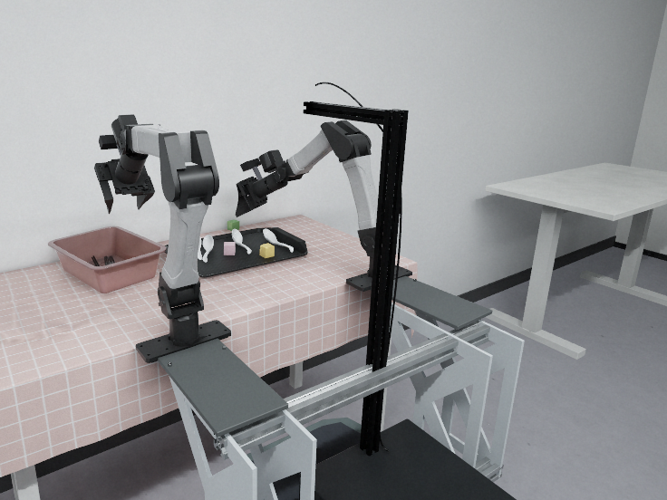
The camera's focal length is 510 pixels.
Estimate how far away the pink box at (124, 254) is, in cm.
146.6
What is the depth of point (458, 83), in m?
2.388
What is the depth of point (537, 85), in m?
2.762
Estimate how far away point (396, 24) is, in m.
2.079
